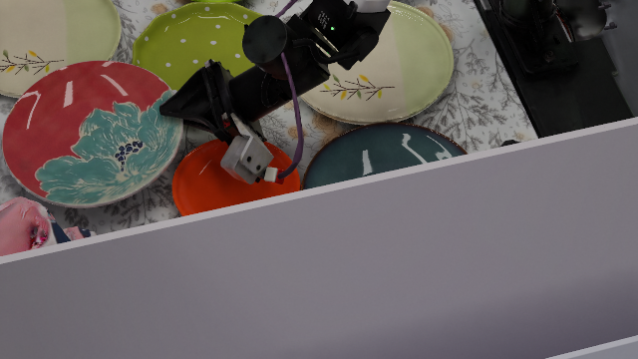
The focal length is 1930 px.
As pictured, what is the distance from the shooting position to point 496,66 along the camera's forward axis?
242.7cm

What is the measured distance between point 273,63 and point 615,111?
0.476 m

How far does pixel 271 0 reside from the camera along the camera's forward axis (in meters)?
2.500

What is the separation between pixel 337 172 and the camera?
7.528 ft

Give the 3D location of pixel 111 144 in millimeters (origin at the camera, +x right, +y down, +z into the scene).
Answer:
(-248, -42, 2297)

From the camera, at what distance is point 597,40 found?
8.047 feet

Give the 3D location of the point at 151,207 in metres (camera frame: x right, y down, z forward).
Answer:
(-0.199, 0.034, 2.284)

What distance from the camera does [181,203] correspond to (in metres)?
2.270

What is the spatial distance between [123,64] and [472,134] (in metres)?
0.434

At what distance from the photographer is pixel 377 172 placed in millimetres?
2303

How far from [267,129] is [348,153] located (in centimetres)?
11.6

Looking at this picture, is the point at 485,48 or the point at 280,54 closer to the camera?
the point at 280,54

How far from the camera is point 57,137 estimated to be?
230.9cm

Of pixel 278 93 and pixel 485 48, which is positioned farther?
pixel 485 48

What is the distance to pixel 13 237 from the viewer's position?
6.886ft

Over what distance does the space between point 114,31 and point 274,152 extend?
29.3 centimetres

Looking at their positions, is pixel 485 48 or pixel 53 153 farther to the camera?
pixel 485 48
